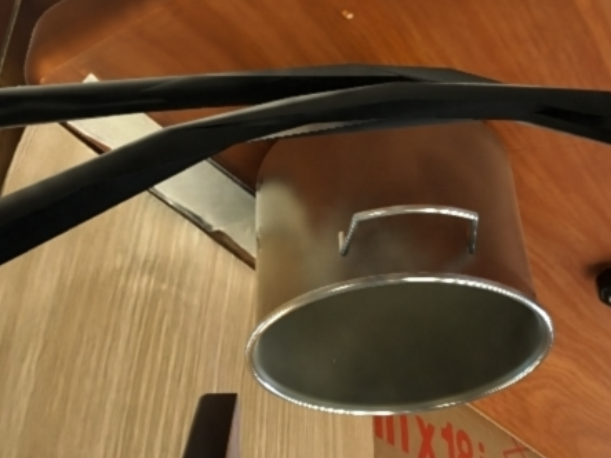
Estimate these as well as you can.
gap fingertips the silver metal pot at <403, 319>: 141 mm
left or right from the fingertips to pixel <112, 426>: left
Aim at pixel <112, 426> image vertical direction: down
pixel <112, 426> distance from viewpoint: 246 mm
